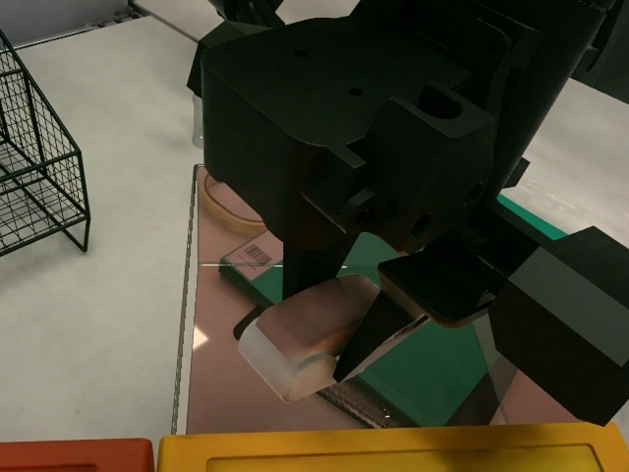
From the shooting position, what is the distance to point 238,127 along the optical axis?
13.8cm

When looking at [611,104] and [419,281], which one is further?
[611,104]

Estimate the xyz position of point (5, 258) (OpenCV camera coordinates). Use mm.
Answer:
(-275, 20, 546)

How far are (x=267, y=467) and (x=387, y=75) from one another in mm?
126

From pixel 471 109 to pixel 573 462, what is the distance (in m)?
0.146

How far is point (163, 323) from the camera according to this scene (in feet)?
1.691

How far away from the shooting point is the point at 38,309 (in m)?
0.510

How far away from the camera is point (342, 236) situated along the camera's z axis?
14.6 cm

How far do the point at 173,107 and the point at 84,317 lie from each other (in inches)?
13.33

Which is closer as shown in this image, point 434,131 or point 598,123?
point 434,131

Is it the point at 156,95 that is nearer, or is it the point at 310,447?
the point at 310,447

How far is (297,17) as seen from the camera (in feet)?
3.306

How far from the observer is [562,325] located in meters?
0.145

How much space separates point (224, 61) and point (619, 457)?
0.611 ft

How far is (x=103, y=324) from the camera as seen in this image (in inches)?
19.93

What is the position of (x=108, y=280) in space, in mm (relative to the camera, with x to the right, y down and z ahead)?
(-183, 40, 542)

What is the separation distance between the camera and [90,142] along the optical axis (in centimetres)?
68.6
